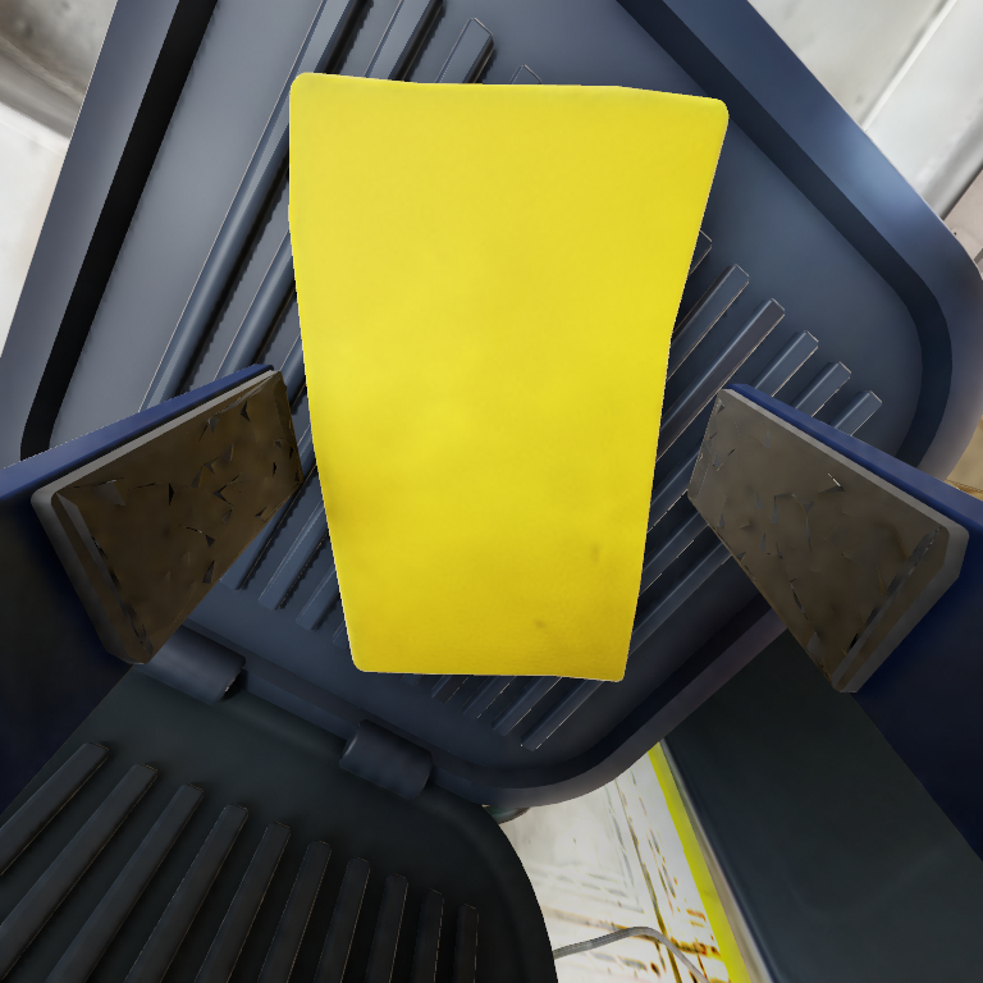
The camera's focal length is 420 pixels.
Operator: How far do I need to slide sideways to line up with the spot at (817,7)? In m, please. Leave out the unit. Count right as positive.
Robot: 0.080
Operator: how should the end effector move to reach the spot at (156,278), relative to itself
In m, please. Leave out the unit. Use signs: + is right and down and forward.
Robot: (-0.079, -0.029, 0.022)
Operator: Lateral shift needed to align the end effector with the spot at (35,270)? In m, please. Leave out the unit. Count right as positive.
Robot: -0.101
